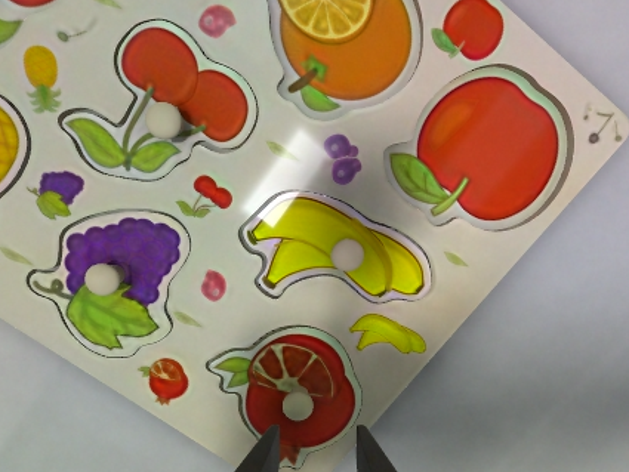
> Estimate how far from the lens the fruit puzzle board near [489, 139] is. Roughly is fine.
That's 5 inches.
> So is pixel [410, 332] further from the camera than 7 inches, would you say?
No
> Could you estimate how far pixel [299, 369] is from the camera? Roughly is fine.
It's 5 inches away.
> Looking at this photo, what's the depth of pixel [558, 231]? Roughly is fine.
Pixel [558, 231] sits about 5 inches away.
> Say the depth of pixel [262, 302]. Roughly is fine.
It's roughly 5 inches from the lens.
